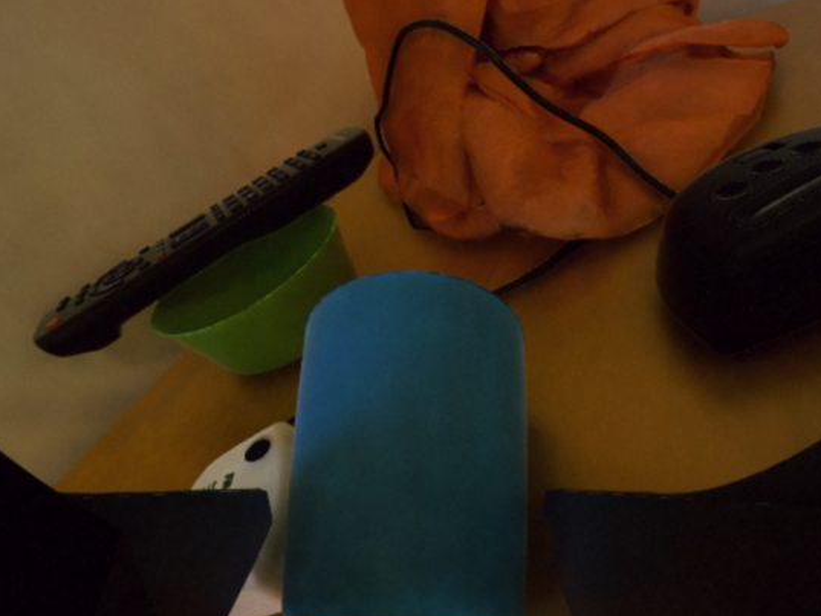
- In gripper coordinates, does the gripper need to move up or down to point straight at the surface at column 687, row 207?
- In gripper coordinates, pointing straight at the surface at column 687, row 207 requires the gripper to move up.
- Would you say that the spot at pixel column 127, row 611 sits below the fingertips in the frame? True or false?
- True.
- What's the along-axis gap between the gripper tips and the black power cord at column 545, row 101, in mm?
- It's 158 mm.
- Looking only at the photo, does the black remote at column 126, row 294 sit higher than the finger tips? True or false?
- True.
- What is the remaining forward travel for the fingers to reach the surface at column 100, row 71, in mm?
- About 238 mm along the axis.
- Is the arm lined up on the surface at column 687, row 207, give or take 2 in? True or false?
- false
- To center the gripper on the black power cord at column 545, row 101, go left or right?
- Right.
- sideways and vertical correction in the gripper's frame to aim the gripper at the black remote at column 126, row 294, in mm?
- Shift 154 mm left and 19 mm up.
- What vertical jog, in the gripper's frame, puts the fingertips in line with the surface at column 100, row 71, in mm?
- In the gripper's frame, the vertical correction needed to align with the surface at column 100, row 71 is 135 mm up.
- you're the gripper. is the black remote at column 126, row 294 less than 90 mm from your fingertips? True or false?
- false
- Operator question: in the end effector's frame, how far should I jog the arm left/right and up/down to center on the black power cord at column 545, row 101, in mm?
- The gripper should go 63 mm right and 110 mm up.
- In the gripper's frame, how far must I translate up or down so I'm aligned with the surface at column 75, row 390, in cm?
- The gripper's vertical error to the surface at column 75, row 390, expressed in its own frame, is 5.3 cm down.
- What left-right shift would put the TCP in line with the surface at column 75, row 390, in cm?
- Best guess: 22.3 cm left.
